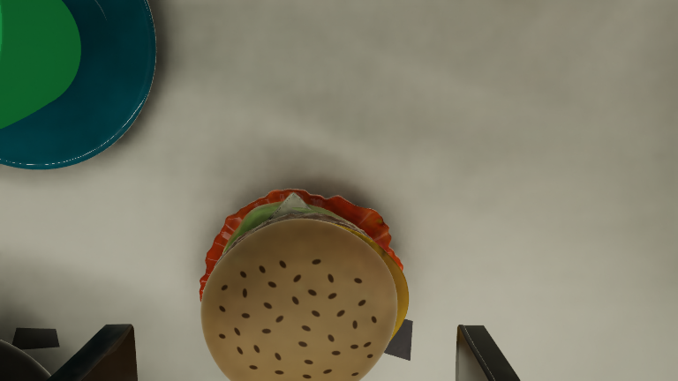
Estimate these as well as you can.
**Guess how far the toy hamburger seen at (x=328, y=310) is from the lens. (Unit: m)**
approximately 0.166 m

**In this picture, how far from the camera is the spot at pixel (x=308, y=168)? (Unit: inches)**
approximately 8.7 in

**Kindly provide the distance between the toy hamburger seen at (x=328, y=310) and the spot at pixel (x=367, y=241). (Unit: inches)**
approximately 1.2 in

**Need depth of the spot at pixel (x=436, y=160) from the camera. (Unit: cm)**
approximately 22.2 cm

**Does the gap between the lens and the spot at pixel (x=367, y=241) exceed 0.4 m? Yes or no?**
no

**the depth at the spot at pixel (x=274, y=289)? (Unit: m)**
approximately 0.166 m

